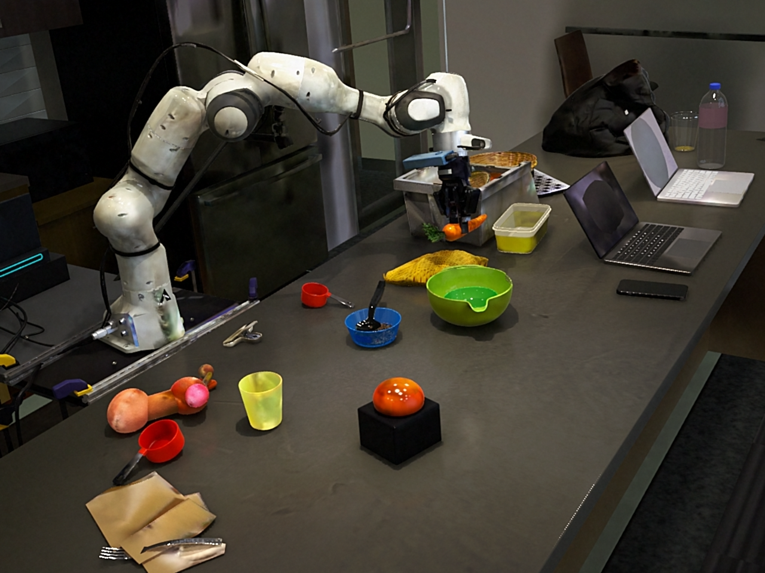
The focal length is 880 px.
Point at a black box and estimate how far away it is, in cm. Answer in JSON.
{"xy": [404, 433], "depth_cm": 143.5}
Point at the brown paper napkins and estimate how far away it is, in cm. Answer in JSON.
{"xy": [153, 501], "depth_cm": 139.7}
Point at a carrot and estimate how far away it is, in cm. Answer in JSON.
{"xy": [453, 234], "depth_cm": 196.3}
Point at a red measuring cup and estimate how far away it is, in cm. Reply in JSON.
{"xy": [311, 290], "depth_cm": 208.6}
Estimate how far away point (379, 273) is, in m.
2.216
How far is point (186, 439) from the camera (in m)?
1.568
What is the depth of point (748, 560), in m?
2.466
